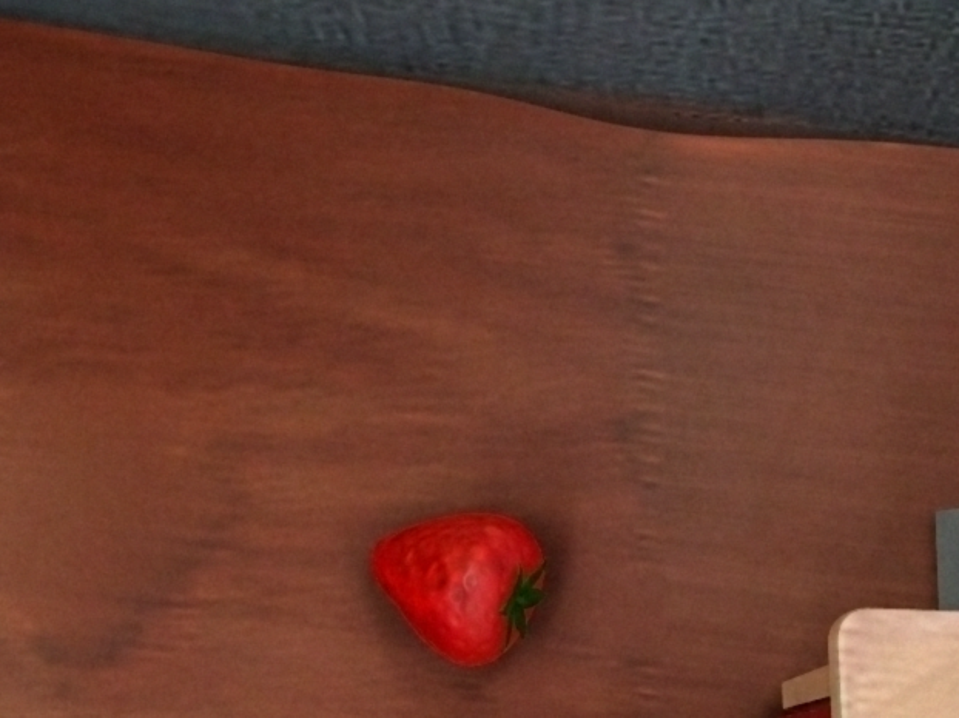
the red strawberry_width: 3.9 cm
